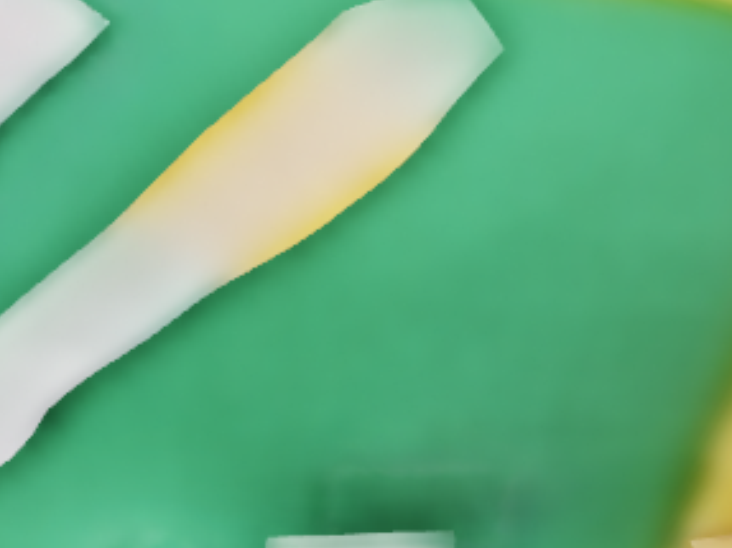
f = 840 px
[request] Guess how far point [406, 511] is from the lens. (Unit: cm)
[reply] ~19.3 cm
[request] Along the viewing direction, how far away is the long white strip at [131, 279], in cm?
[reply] ~16.3 cm
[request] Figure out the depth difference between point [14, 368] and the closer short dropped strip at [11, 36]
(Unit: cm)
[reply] ~2.3 cm
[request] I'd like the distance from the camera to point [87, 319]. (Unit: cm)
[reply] ~16.6 cm
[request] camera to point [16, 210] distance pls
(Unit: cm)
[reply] ~16.3 cm
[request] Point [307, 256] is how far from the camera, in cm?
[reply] ~16.7 cm
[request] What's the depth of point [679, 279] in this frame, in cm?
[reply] ~17.0 cm
